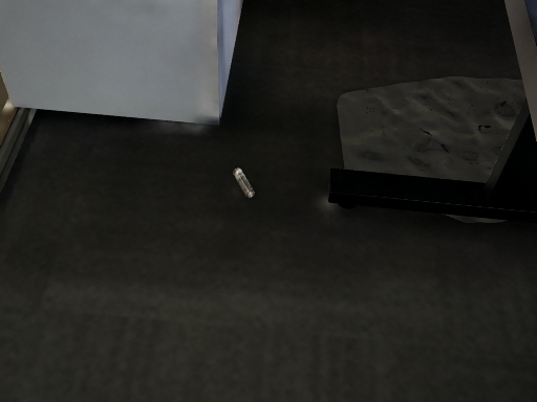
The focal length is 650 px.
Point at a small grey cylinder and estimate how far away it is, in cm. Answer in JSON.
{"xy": [248, 188], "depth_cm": 112.5}
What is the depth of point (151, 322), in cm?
97.1
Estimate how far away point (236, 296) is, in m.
1.01
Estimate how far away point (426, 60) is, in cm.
140.0
